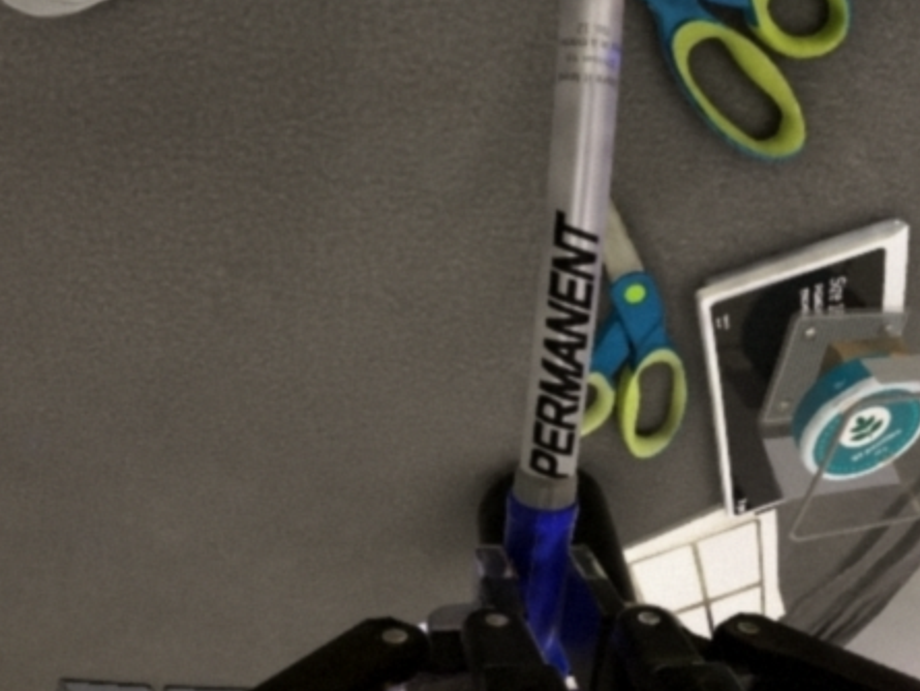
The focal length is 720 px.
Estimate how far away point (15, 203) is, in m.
0.262
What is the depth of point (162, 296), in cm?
30.8
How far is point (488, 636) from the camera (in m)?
0.117
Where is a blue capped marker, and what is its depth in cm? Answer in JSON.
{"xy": [600, 58], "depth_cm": 11.9}
